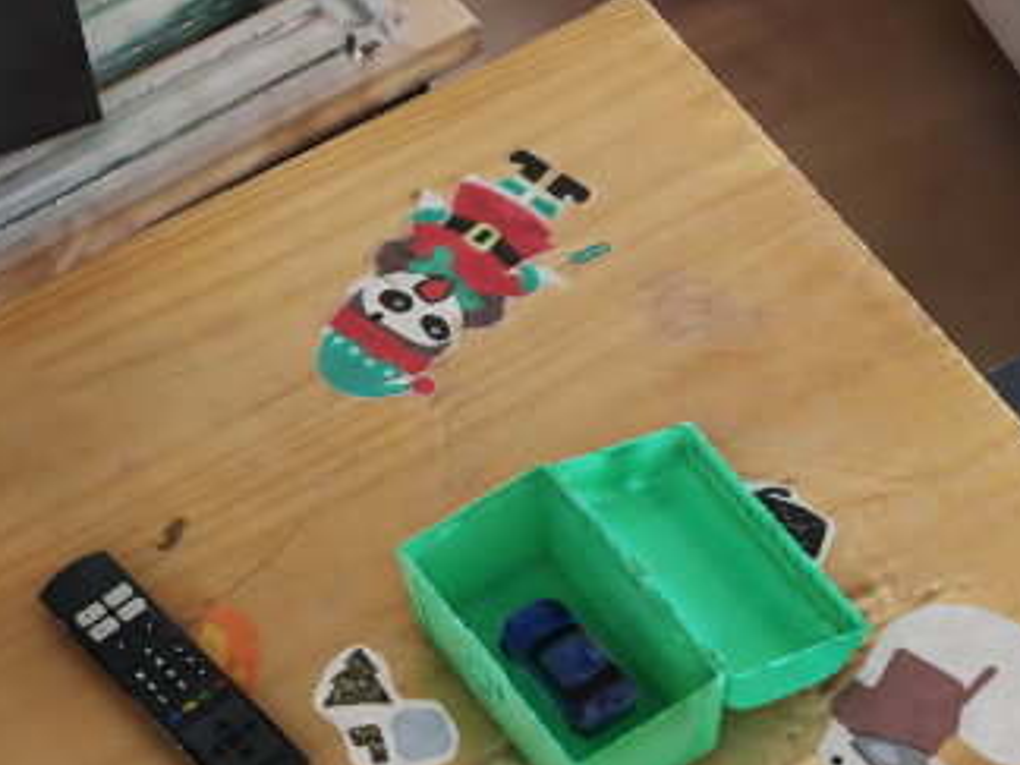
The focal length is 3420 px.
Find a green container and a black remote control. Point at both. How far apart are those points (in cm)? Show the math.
Green container: pixel (678, 524), depth ≈ 151.3 cm
Black remote control: pixel (92, 599), depth ≈ 149.8 cm
Difference across the image ≈ 25.9 cm
Depth difference = 151.3 - 149.8 = 1.5 cm
Distance = √(difference across the image² + depth difference²) = √(25.9² + 1.5²) = 25.9 cm
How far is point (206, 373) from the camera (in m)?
1.58
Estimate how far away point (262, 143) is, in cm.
194.2
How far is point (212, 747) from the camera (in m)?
1.45
